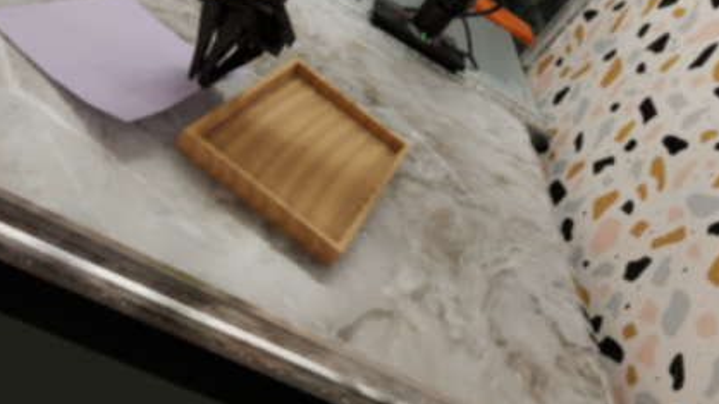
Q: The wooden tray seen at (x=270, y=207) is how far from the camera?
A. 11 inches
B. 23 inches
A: B
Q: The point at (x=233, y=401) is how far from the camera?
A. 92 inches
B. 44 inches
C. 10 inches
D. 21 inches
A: D
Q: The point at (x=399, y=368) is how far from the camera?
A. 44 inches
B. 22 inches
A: B
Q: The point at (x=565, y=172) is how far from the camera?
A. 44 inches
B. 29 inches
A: A
